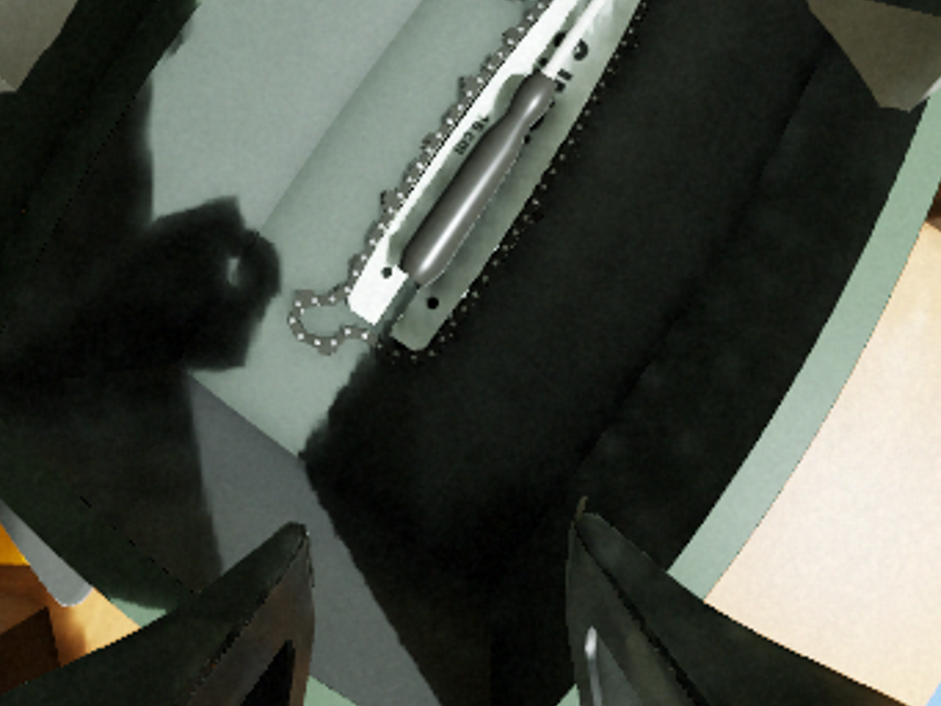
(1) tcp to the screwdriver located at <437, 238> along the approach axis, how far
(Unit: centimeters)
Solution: Something like 13.3 centimeters.
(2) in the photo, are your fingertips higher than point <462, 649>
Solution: Yes.
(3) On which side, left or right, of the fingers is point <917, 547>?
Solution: Easy: right.
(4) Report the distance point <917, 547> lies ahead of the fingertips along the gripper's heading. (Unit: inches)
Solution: About 3.7 inches along the axis.
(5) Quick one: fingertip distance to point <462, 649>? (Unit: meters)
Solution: 0.097 meters.
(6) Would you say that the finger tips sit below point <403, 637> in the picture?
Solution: No.
